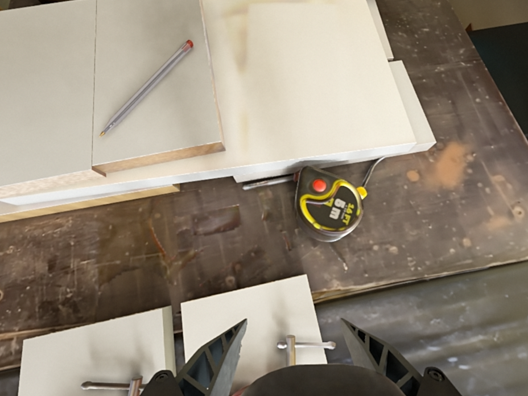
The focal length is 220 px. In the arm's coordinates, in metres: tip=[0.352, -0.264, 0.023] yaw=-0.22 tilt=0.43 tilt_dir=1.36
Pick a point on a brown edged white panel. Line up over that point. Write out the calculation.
Brown edged white panel: pixel (170, 13)
Spot straight below the gripper: (292, 308)
Error right in the image ~ -0.146 m
Error up in the image ~ 0.331 m
Image right, in the arm's axes = (cos(yaw), sin(yaw)) = (cos(-0.22), sin(-0.22)) = (0.976, -0.218)
Image up, in the arm's axes = (-sin(yaw), cos(yaw)) = (0.218, 0.976)
Move = error right * image right + error up * image up = -0.146 * (0.976, -0.218) + 0.331 * (0.218, 0.976) = (-0.070, 0.355) m
Goal = tip + move = (0.352, -0.264) + (-0.070, 0.355) = (0.282, 0.091) m
Distance to move = sqrt((-0.070)**2 + 0.355**2) = 0.362 m
Lined up before the move (within 0.02 m)? 0.362 >= 0.02, so no
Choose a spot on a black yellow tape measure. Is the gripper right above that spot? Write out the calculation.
Black yellow tape measure: pixel (314, 209)
Spot straight below the gripper: (292, 308)
Error right in the image ~ 0.021 m
Error up in the image ~ 0.092 m
Image right, in the arm's axes = (cos(yaw), sin(yaw)) = (cos(-0.22), sin(-0.22)) = (0.976, -0.218)
Image up, in the arm's axes = (-sin(yaw), cos(yaw)) = (0.218, 0.976)
Move = error right * image right + error up * image up = 0.021 * (0.976, -0.218) + 0.092 * (0.218, 0.976) = (0.041, 0.085) m
Goal = tip + move = (0.352, -0.264) + (0.041, 0.085) = (0.393, -0.179) m
Distance to move = sqrt(0.041**2 + 0.085**2) = 0.094 m
Lined up (within 0.02 m)? 0.094 >= 0.02, so no
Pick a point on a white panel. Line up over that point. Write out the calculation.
White panel: pixel (325, 44)
Spot straight below the gripper: (292, 308)
Error right in the image ~ 0.042 m
Error up in the image ~ 0.308 m
Image right, in the arm's axes = (cos(yaw), sin(yaw)) = (cos(-0.22), sin(-0.22)) = (0.976, -0.218)
Image up, in the arm's axes = (-sin(yaw), cos(yaw)) = (0.218, 0.976)
Move = error right * image right + error up * image up = 0.042 * (0.976, -0.218) + 0.308 * (0.218, 0.976) = (0.108, 0.291) m
Goal = tip + move = (0.352, -0.264) + (0.108, 0.291) = (0.460, 0.027) m
Distance to move = sqrt(0.108**2 + 0.291**2) = 0.310 m
Lined up before the move (within 0.02 m)? 0.310 >= 0.02, so no
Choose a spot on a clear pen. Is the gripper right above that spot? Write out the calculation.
Clear pen: pixel (123, 110)
Spot straight below the gripper: (292, 308)
Error right in the image ~ -0.169 m
Error up in the image ~ 0.186 m
Image right, in the arm's axes = (cos(yaw), sin(yaw)) = (cos(-0.22), sin(-0.22)) = (0.976, -0.218)
Image up, in the arm's axes = (-sin(yaw), cos(yaw)) = (0.218, 0.976)
Move = error right * image right + error up * image up = -0.169 * (0.976, -0.218) + 0.186 * (0.218, 0.976) = (-0.124, 0.218) m
Goal = tip + move = (0.352, -0.264) + (-0.124, 0.218) = (0.228, -0.046) m
Distance to move = sqrt((-0.124)**2 + 0.218**2) = 0.251 m
Lined up (within 0.02 m)? 0.251 >= 0.02, so no
